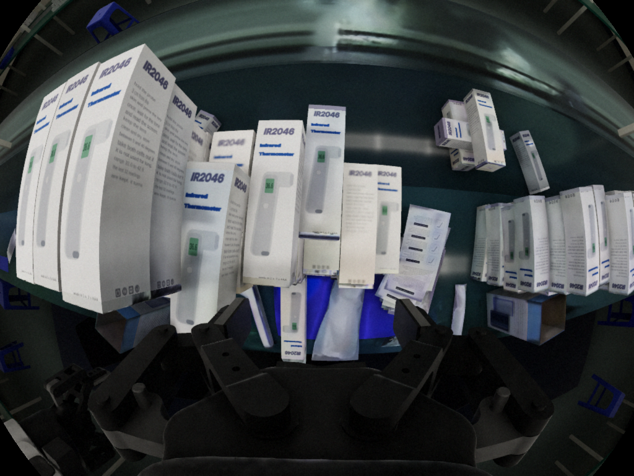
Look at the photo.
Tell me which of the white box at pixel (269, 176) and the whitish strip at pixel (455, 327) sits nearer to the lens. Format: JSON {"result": "white box"}
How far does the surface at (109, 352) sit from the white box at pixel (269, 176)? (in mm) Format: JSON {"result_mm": 1289}
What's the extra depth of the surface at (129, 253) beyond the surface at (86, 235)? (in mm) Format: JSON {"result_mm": 25}
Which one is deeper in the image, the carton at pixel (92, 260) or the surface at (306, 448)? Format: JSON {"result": "carton at pixel (92, 260)"}
